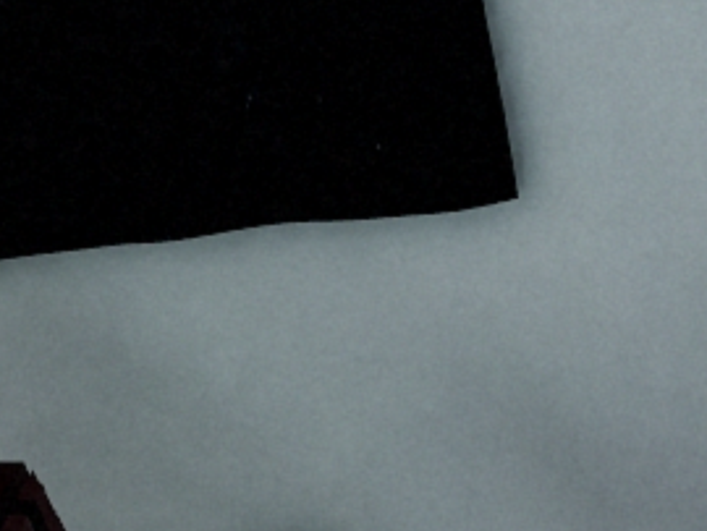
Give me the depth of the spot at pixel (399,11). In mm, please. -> 217mm
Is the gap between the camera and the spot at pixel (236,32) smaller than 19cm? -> nope
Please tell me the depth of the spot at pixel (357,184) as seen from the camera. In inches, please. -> 9.3in
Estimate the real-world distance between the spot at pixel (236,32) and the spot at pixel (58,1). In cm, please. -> 7.1cm
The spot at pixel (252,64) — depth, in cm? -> 24.6cm
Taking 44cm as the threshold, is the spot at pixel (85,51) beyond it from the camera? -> nope
